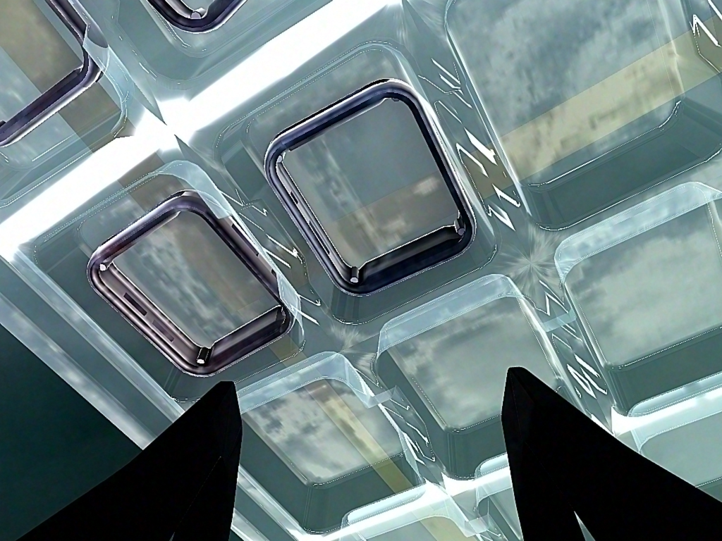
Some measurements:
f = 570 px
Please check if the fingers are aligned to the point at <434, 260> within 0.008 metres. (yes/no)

no

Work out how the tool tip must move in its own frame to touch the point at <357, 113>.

0.002 metres left, 0.044 metres up and 0.048 metres forward

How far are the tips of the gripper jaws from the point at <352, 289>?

0.047 metres

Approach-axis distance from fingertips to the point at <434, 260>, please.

0.047 metres

